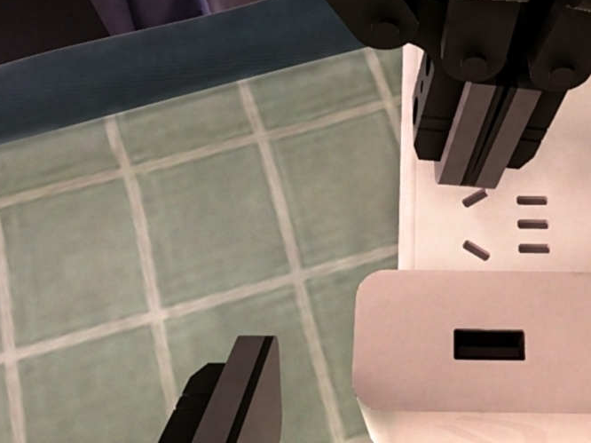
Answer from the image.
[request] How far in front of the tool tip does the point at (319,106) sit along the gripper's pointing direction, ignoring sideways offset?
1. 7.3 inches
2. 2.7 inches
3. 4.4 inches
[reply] 3
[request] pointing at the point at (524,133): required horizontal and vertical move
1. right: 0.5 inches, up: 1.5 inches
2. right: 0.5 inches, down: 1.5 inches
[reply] 1
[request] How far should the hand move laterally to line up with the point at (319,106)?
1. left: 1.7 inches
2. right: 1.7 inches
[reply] 1
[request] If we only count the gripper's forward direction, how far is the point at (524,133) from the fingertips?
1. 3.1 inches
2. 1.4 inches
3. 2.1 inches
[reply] 2
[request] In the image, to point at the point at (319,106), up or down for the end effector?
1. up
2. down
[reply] 1
